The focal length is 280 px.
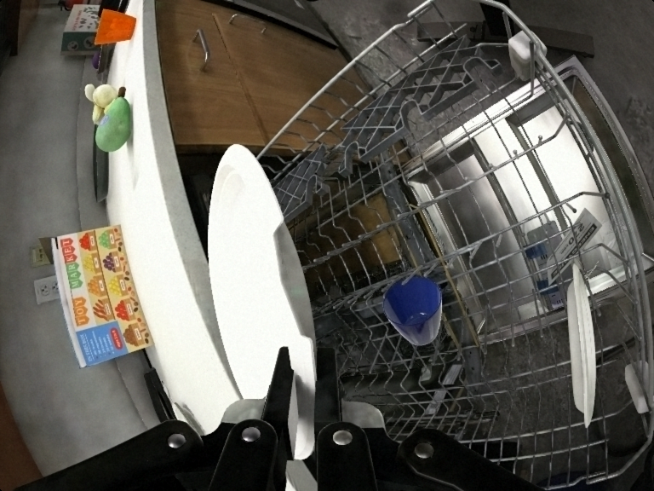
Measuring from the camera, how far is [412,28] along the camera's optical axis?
81.3 centimetres

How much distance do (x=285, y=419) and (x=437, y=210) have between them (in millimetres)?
760

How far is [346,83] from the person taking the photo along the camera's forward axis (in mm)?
766

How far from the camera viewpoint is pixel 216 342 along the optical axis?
0.796 ft

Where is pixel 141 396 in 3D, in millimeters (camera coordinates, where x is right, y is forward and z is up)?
(-525, 594, -429)

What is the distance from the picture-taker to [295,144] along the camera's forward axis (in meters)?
0.474

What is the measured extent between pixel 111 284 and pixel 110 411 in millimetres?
413

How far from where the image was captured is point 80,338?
0.375m

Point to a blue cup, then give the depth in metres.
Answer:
(420, 301), 0.389 metres

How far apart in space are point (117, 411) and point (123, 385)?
8.2cm

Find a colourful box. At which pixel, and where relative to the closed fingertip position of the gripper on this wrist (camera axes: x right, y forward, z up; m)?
(106,274), offset (-0.457, 0.361, -0.014)

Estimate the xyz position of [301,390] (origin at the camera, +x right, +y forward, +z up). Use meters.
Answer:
(-0.008, 0.082, -0.047)

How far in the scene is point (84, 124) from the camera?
0.720 meters

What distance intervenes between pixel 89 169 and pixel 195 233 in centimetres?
85.1

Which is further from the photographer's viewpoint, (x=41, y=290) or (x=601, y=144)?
(x=41, y=290)

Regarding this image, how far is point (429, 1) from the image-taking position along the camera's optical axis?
0.170 metres

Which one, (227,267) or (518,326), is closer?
(227,267)

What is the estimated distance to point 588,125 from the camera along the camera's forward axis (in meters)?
0.123

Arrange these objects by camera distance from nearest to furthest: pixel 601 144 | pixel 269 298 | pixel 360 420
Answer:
1. pixel 360 420
2. pixel 269 298
3. pixel 601 144
